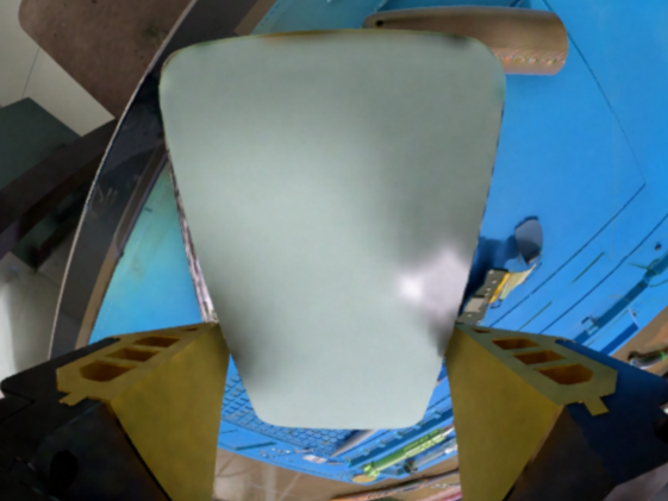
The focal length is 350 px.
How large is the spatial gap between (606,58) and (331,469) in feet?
1.176

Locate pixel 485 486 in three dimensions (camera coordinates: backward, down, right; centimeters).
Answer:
(-6.2, 5.3, 3.4)

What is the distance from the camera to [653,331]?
0.211m

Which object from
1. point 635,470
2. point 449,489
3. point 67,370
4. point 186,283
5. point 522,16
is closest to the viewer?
point 635,470

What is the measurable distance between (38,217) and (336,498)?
467 millimetres

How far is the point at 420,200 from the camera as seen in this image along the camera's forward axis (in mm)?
69

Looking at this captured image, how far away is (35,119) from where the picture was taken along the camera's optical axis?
0.684 meters

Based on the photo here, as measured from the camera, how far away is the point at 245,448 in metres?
0.257

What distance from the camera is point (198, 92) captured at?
57 millimetres

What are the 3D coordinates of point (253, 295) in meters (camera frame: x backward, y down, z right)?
(-0.087, 0.011, -0.021)

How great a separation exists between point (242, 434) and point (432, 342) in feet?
0.707

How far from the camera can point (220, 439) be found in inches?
9.90

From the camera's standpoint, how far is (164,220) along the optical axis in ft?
0.448

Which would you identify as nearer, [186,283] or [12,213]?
[186,283]

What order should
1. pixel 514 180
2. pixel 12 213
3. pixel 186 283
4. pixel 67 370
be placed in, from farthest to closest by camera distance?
pixel 12 213
pixel 186 283
pixel 514 180
pixel 67 370

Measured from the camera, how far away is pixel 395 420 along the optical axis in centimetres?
12.7

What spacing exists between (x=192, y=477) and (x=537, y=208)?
162 mm

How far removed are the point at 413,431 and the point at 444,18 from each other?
0.261 m

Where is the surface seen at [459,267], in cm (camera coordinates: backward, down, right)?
(-7.9, 0.4, 2.9)

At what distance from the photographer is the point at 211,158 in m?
0.066

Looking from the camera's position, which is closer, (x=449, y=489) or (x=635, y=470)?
(x=635, y=470)

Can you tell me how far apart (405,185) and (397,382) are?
0.070m

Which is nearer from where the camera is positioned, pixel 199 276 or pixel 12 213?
pixel 199 276
